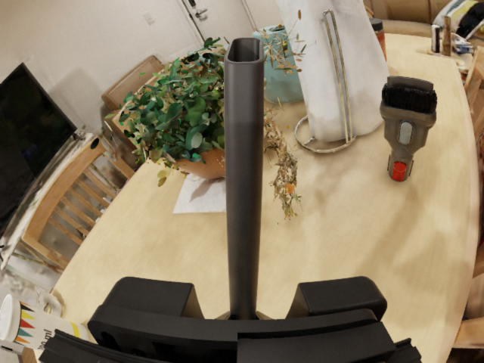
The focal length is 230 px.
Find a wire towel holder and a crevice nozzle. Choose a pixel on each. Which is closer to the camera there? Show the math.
Wire towel holder: at (296, 135), depth ≈ 42.7 cm
Crevice nozzle: at (244, 265), depth ≈ 10.5 cm
Depths: 10.5 < 42.7
Answer: crevice nozzle
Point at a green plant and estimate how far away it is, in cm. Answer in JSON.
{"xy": [183, 144], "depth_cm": 31.1}
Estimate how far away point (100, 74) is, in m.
1.470
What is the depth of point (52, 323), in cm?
25.7
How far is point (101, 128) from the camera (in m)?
1.604
